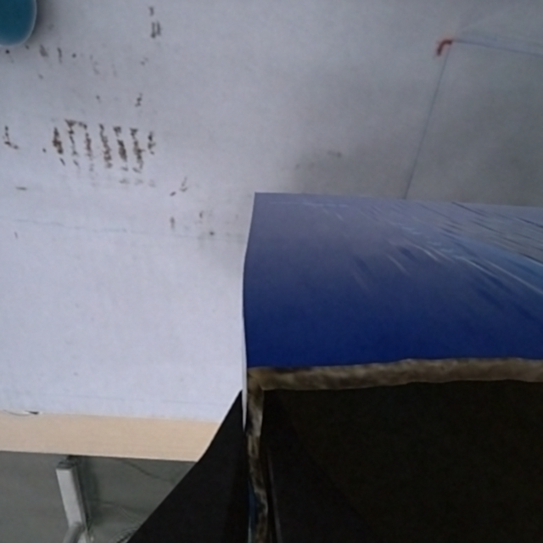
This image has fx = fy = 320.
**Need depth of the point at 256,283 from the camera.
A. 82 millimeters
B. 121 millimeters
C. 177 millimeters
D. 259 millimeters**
A. 82 millimeters

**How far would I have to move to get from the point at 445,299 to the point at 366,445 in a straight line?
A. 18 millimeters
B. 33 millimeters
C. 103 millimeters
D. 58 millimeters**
C. 103 millimeters

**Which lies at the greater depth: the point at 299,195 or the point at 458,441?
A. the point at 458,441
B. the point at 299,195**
B. the point at 299,195

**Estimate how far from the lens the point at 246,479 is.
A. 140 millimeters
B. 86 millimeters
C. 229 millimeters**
B. 86 millimeters

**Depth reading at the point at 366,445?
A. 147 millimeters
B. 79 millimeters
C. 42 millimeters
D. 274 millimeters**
A. 147 millimeters

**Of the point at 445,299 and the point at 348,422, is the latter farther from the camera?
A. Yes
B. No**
A. Yes

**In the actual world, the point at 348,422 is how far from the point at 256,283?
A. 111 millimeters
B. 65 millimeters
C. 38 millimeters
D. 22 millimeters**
A. 111 millimeters

